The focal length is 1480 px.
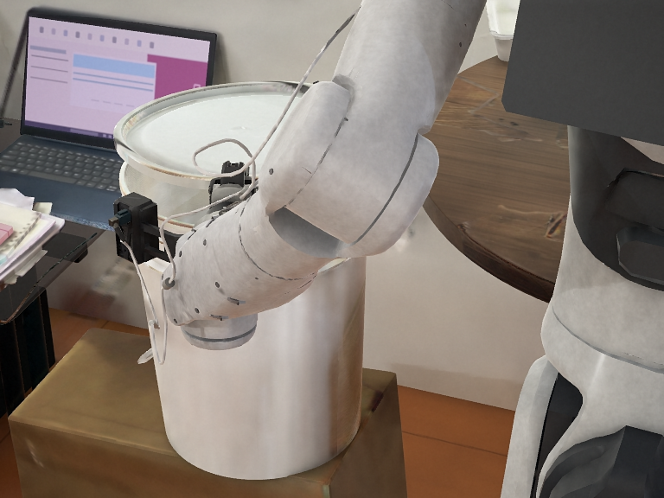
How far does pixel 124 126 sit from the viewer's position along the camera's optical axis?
175.0 centimetres

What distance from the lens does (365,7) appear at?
1.155 m

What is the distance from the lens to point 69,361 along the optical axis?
82.63 inches

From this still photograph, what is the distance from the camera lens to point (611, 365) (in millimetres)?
1234

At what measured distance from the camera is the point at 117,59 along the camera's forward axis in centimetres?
258.2

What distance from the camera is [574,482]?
120.5 cm

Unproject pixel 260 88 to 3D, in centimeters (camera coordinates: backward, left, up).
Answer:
(-186.7, 9.0, 20.2)

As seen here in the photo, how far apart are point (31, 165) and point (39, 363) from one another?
367mm

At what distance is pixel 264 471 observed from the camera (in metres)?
1.849

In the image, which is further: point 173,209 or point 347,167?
point 173,209

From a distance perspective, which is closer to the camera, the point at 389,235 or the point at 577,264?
the point at 389,235

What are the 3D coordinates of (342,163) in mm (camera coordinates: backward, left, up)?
(-1069, -8, 62)

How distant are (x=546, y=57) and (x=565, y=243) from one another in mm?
264

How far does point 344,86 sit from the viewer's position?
1.127m

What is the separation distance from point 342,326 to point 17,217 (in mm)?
754

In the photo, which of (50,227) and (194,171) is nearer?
(194,171)

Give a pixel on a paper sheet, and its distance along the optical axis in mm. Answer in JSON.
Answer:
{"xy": [33, 234], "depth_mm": 2299}

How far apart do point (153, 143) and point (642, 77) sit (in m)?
0.782
